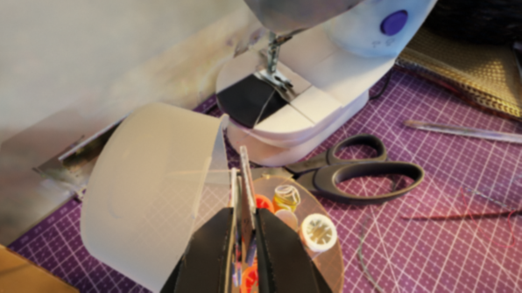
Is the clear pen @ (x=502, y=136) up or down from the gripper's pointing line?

In the gripper frame, the vertical direction toward the clear pen @ (x=502, y=136) is down.

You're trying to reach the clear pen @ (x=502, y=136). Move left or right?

The answer is right.

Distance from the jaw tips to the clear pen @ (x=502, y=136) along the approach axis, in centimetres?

About 15.0 centimetres.

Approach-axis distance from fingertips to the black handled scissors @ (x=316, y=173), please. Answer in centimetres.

Estimated 11.2 centimetres.

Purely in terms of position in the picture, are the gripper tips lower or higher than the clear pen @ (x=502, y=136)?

In the picture, the gripper tips appear lower than the clear pen @ (x=502, y=136).

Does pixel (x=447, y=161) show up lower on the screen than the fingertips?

No.

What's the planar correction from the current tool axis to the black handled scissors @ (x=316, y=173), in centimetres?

In the gripper frame, pointing the fingers straight at the black handled scissors @ (x=316, y=173) calls for a shift of 6.0 centimetres right and 6.1 centimetres down.

